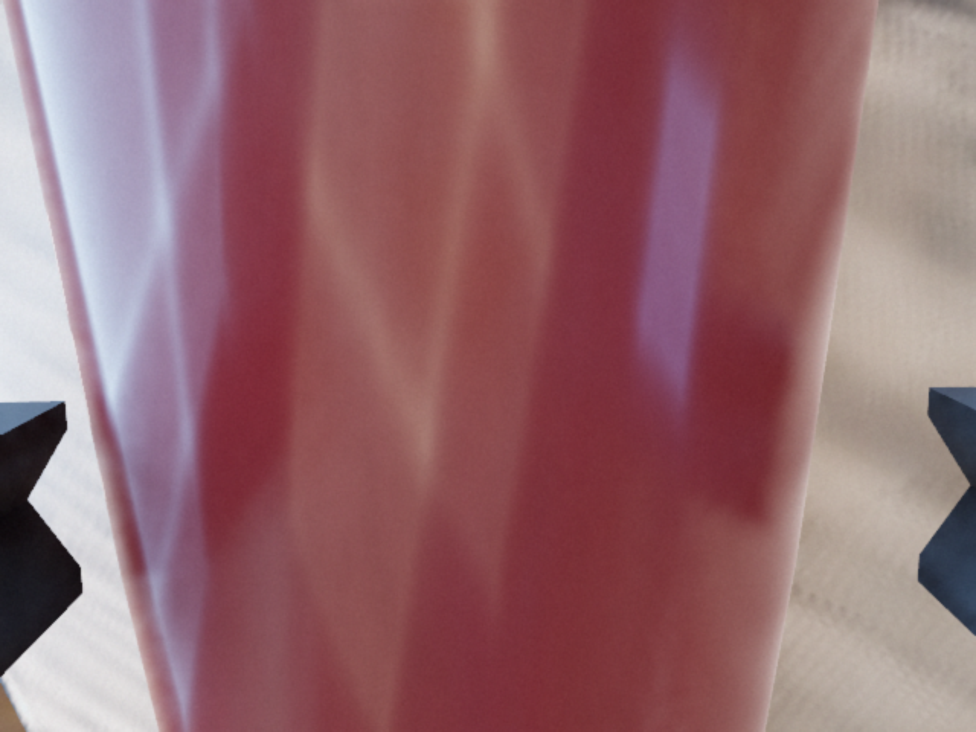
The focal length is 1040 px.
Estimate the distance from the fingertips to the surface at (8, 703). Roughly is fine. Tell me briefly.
42 cm away.
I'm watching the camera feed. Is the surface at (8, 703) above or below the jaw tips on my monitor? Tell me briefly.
The surface at (8, 703) appears below the jaw tips in the image.
